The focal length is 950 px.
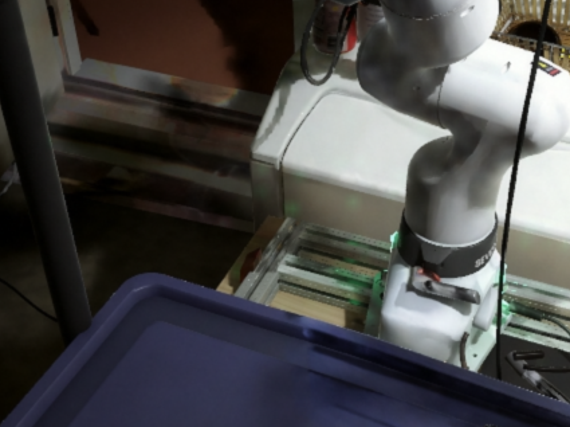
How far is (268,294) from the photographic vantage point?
1303 millimetres

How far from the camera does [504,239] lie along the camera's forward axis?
0.96m

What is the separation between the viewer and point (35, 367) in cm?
226.4

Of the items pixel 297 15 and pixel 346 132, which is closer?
pixel 346 132

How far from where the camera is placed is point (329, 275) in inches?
51.48

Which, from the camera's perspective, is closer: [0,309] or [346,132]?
[346,132]

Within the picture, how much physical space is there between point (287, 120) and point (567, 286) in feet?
1.62

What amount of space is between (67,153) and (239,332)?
1.72 m

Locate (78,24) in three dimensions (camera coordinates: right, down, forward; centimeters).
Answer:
(-67.4, -61.6, 312.9)

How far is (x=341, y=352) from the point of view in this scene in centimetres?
104.3

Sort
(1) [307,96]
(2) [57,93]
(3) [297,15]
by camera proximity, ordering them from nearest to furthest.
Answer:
(1) [307,96]
(3) [297,15]
(2) [57,93]

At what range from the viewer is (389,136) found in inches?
56.35

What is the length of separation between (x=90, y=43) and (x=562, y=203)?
2.05m

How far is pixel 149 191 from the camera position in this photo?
264.2cm

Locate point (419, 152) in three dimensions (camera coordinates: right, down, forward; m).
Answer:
(0.158, -0.072, 1.116)

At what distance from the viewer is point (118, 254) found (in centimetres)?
254.8

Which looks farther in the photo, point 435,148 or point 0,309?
point 0,309

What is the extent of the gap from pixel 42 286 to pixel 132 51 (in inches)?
34.44

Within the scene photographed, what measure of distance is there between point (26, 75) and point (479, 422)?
1.813 feet

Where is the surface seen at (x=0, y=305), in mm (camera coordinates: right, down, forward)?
(-705, 227, 2422)

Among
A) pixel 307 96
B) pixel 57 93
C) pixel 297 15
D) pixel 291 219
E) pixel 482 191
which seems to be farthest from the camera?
pixel 57 93

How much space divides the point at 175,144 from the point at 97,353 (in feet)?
5.49

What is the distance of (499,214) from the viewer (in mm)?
1348
